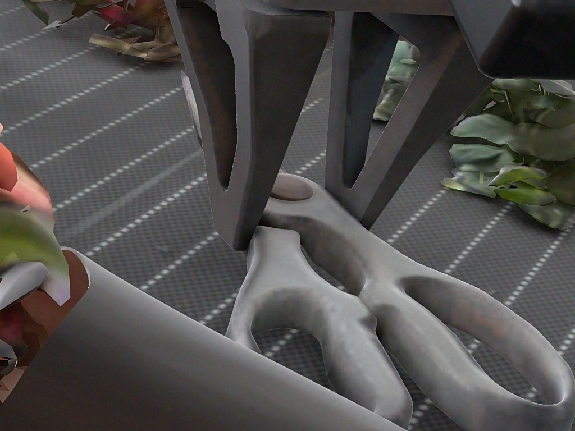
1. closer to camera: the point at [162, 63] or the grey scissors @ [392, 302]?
the grey scissors @ [392, 302]
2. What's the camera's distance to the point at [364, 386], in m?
0.415 meters
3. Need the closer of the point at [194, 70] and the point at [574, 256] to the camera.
the point at [194, 70]
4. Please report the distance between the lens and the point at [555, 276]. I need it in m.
0.536 meters
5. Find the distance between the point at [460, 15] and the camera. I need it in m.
0.373 meters
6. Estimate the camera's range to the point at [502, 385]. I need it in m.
0.465 meters
